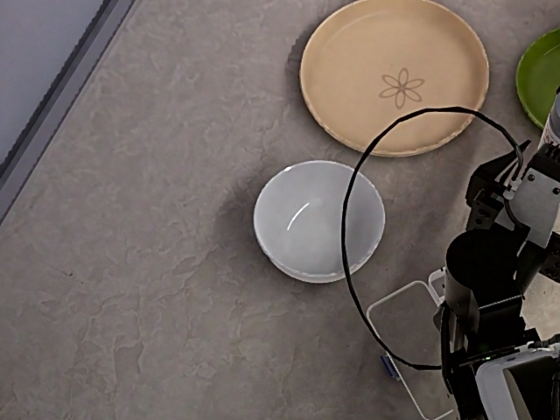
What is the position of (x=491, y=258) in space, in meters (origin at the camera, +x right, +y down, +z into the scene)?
(0.169, 0.039, 0.838)

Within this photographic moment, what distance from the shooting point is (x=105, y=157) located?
1.140 m

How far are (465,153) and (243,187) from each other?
23.9 cm

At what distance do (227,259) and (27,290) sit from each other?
0.208 m

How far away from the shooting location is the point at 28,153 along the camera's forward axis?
3.798 feet

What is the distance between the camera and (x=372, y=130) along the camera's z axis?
1.125 m

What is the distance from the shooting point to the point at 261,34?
119.4 centimetres

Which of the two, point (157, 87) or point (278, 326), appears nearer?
point (278, 326)

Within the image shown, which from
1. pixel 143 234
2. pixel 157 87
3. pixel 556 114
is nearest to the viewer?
pixel 556 114

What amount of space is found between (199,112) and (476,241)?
16.41 inches

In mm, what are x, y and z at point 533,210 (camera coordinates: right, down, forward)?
(217, 0, 896)

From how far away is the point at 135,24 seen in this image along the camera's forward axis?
121.3 centimetres

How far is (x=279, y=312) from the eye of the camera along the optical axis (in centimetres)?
104.8

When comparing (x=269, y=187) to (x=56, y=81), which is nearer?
(x=269, y=187)

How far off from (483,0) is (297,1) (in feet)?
0.695

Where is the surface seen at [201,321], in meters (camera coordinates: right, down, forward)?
(-0.079, 0.112, 1.050)

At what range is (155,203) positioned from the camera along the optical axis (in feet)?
3.645

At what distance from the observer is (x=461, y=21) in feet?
3.773

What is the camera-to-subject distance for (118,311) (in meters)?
1.061

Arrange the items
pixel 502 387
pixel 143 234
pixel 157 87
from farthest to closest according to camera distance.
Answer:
pixel 157 87 → pixel 143 234 → pixel 502 387

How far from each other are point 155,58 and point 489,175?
17.10 inches

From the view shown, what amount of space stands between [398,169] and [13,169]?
443mm
